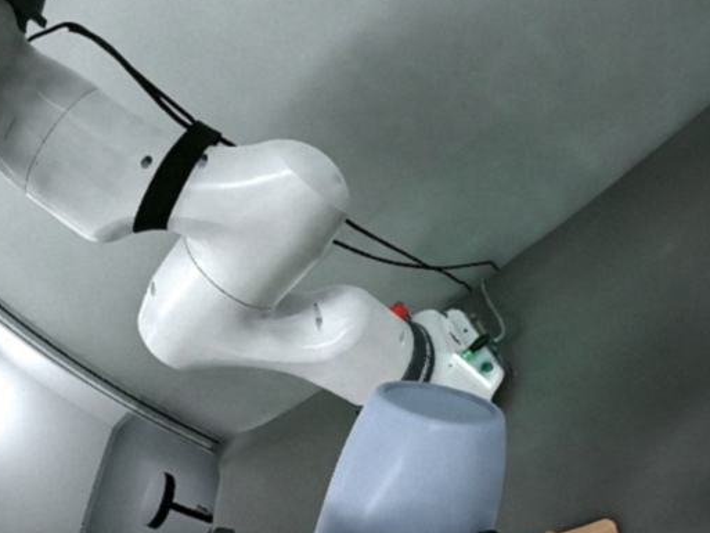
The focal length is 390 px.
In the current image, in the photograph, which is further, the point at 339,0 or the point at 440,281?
the point at 440,281

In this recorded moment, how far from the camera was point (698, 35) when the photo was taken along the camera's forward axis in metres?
0.38

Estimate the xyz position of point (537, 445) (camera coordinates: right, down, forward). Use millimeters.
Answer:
(210, 203, 385)

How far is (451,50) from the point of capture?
0.43 m

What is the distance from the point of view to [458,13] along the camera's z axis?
0.40 m

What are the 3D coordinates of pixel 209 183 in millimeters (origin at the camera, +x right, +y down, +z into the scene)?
(-107, -61, 272)

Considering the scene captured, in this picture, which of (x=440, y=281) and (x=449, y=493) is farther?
(x=440, y=281)

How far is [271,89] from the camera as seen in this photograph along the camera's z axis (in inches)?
17.97

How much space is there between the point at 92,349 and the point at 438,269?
0.75 metres

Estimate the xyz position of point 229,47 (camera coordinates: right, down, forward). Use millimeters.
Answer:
(-156, -272, 420)

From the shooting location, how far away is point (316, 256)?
32.4 centimetres

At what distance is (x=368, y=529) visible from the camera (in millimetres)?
112

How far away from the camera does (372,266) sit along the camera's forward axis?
0.62m

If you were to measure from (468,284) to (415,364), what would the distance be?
11.72 inches

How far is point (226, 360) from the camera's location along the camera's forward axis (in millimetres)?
341

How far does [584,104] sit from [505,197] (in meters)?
0.19

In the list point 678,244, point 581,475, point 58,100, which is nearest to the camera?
point 58,100

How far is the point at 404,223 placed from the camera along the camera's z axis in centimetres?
57.9

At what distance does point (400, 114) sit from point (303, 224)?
26.9 cm

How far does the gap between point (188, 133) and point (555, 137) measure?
0.48 metres

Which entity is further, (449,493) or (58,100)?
(58,100)

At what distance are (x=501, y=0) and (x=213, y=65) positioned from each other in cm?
37.0

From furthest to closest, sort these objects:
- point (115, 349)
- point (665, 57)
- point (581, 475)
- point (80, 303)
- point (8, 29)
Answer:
point (115, 349) > point (80, 303) > point (665, 57) > point (581, 475) > point (8, 29)
